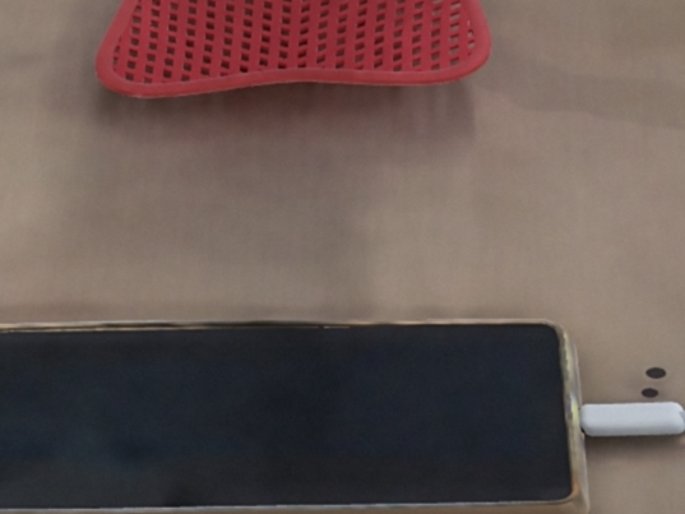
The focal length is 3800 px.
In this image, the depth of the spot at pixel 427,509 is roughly 868 millimetres.
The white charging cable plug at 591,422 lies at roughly 899 millimetres from the camera.
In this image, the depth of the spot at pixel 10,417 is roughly 902 millimetres.
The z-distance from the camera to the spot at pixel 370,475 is 880 millimetres.
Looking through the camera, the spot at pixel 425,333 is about 931 millimetres away.
